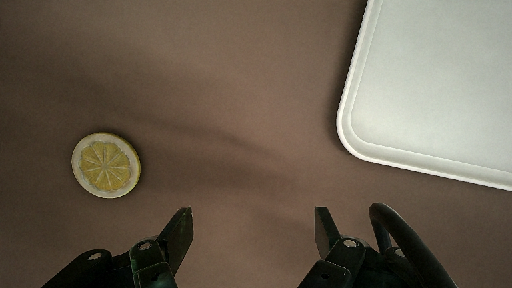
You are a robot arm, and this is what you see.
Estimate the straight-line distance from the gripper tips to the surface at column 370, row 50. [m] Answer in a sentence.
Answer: The fingertips are 0.150 m from the surface at column 370, row 50.
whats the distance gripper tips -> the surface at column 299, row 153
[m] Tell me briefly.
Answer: My estimate: 0.075 m.
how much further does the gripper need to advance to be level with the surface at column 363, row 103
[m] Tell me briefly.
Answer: Approx. 0.056 m.
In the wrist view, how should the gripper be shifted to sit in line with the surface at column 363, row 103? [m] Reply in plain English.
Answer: 0.082 m to the right and 0.071 m up in the tool frame.
